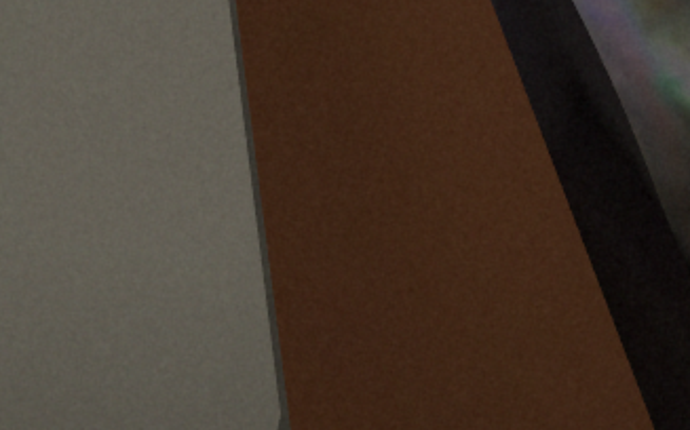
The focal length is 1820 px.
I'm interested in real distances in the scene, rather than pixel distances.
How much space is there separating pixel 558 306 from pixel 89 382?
0.307ft

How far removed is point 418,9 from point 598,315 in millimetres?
54

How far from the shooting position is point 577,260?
254 millimetres

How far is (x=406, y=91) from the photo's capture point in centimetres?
26.5

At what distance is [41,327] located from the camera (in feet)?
0.578

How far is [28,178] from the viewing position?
183mm

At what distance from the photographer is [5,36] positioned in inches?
7.50

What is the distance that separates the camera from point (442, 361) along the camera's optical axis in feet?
0.809

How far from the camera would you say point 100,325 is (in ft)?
0.578

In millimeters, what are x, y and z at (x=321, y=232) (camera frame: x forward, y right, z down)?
(255, -3, 2)

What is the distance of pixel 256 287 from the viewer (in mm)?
178

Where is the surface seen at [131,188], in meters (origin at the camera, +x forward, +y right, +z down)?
(0.183, -0.021, -0.003)

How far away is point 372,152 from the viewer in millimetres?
260

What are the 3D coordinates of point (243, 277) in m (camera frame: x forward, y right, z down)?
(0.179, -0.010, 0.006)
